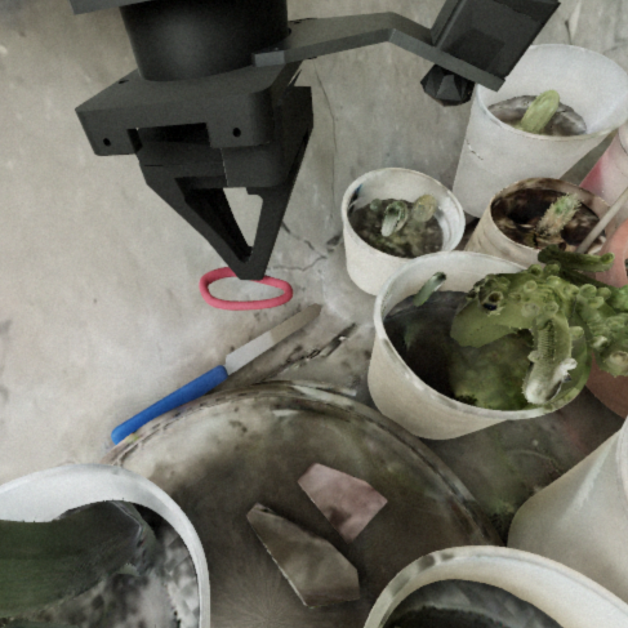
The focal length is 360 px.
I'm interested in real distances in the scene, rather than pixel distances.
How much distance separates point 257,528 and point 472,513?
12.7 cm

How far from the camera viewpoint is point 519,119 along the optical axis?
37.8 cm

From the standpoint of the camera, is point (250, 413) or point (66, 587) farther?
point (250, 413)

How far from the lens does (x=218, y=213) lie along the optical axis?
0.19 meters

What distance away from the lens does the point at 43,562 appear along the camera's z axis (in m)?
0.08

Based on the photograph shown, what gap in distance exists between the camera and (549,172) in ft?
1.14

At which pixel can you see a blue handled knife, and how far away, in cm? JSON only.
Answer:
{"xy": [288, 325], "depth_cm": 30.6}

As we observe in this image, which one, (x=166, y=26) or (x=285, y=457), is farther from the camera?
(x=285, y=457)

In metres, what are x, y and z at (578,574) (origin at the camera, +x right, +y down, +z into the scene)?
(0.089, 0.094, 0.133)

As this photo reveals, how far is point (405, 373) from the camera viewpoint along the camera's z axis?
0.20m

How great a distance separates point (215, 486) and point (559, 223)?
304 mm

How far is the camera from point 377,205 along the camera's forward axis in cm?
33.5

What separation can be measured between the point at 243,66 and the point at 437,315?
195mm

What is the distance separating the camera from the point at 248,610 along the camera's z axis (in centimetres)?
17.0

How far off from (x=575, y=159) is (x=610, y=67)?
2.97 inches

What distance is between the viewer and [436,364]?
24.4 cm

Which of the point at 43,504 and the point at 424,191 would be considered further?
the point at 424,191

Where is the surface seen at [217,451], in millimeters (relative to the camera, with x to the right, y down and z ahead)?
(-67, 95, 220)
